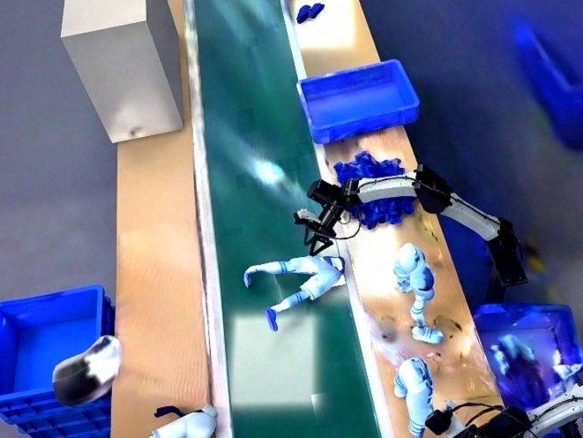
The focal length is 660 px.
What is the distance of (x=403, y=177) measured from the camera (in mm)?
1919

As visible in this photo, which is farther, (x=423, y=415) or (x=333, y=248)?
(x=333, y=248)

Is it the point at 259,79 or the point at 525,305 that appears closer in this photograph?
the point at 525,305

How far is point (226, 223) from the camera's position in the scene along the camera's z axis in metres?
2.353

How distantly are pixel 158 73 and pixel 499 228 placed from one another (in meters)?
1.330

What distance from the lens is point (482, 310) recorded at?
7.254 feet

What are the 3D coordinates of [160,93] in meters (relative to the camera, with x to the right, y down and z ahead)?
(-0.500, -0.478, 2.509)

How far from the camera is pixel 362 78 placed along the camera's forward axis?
2627mm

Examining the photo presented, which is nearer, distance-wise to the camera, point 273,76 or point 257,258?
point 257,258

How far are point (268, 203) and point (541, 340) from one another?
1051 mm

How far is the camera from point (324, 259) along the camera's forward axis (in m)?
2.125

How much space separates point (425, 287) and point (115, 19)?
4.565 ft

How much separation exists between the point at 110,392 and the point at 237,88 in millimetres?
1321

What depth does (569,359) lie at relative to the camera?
2.136 meters

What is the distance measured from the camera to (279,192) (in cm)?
240.9

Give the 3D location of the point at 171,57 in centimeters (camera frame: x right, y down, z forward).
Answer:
(-48.8, -65.5, 268.7)

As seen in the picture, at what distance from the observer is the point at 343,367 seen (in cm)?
196.6
